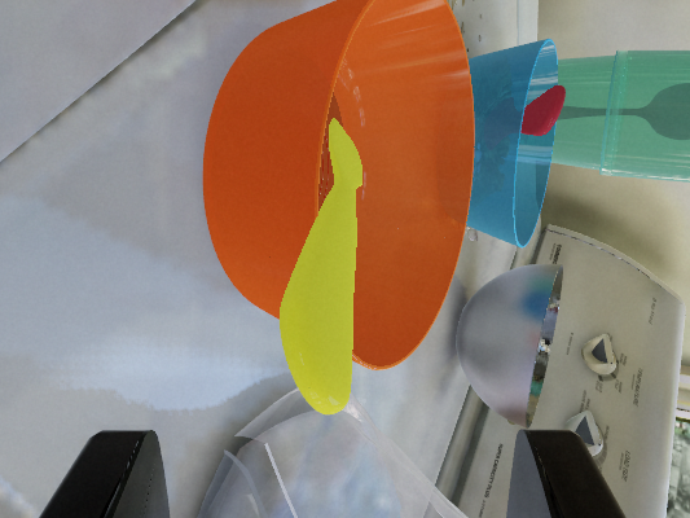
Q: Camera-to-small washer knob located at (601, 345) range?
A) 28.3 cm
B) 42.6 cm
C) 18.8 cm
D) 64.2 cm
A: D)
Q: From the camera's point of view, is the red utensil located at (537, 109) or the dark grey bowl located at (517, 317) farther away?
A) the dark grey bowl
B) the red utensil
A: A)
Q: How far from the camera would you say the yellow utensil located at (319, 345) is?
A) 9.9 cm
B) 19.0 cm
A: A)
